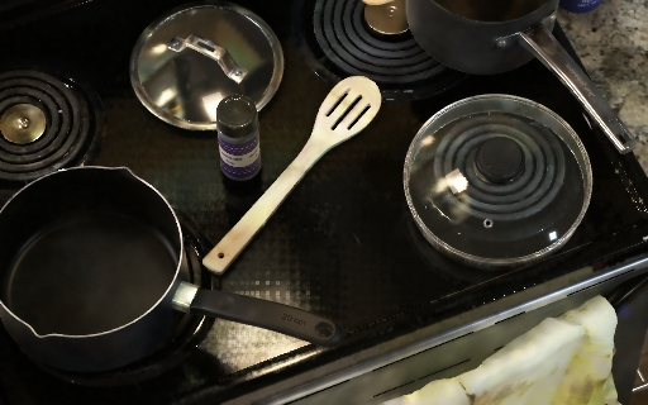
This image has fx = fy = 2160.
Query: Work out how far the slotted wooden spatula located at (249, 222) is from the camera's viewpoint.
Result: The slotted wooden spatula located at (249, 222) sits about 2.36m away.
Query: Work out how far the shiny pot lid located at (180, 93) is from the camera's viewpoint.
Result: The shiny pot lid located at (180, 93) sits about 2.44m away.
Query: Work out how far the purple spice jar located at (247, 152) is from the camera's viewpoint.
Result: The purple spice jar located at (247, 152) sits about 2.35m away.
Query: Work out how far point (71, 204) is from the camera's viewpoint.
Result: Point (71, 204) sits about 2.35m away.
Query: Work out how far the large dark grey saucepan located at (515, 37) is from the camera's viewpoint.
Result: The large dark grey saucepan located at (515, 37) sits about 2.38m away.
